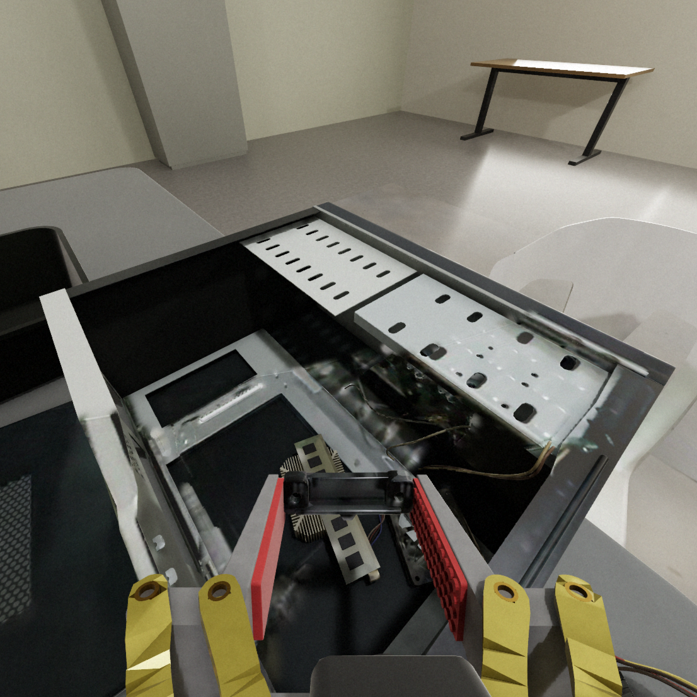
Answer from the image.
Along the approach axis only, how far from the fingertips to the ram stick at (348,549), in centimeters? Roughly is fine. Roughly 10 cm ahead of the tips.
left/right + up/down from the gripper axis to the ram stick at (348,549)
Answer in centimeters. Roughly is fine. Move the gripper 1 cm right and 12 cm down.
